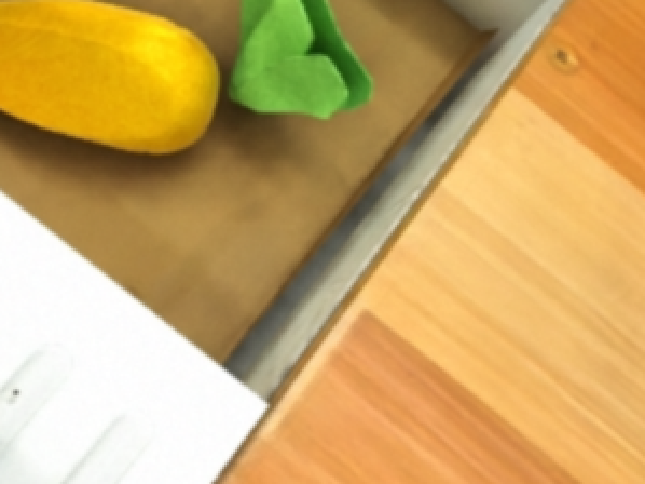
The yellow carrot toy near [31, 55] lies at roughly 21.4 cm from the camera.
The camera is separated from the surface at [147, 251] by 24.3 cm.
The camera's distance to the surface at [467, 435] comes out to 15.0 cm.
